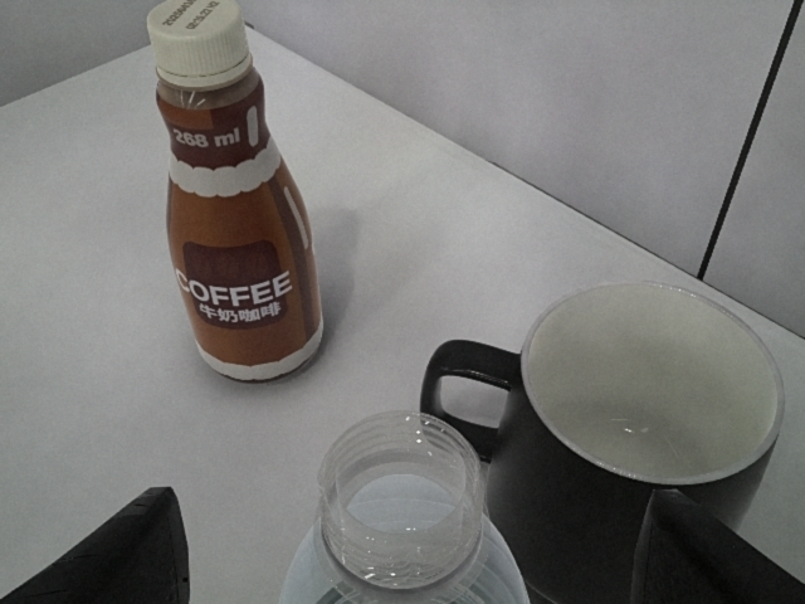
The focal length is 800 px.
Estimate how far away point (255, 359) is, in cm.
34.5
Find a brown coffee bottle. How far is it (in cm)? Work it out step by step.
Pixel: (245, 267)
Endpoints: (166, 231), (306, 211)
Size in the image = sqrt((306 - 166)**2 + (231 - 211)**2) = 141 px
Physical size ~ 5.5 cm
Distance = focal length * physical size / size in the image = 800 * 5.5 / 141 = 31.2 cm
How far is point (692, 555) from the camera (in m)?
0.098
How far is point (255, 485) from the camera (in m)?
0.329
